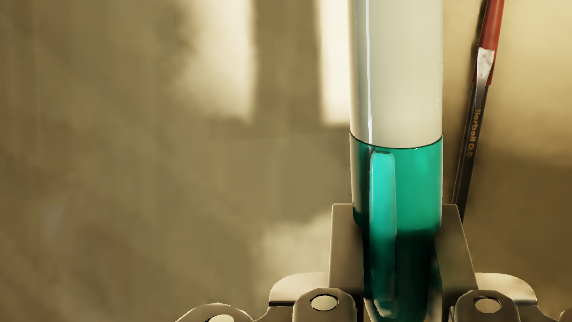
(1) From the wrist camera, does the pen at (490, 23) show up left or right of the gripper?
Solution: Going by the photo, right.
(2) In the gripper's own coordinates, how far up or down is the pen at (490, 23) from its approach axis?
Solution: It's 1.0 inches down in the gripper's frame.
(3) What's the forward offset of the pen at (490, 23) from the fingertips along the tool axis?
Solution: I'd say 10.2 inches.
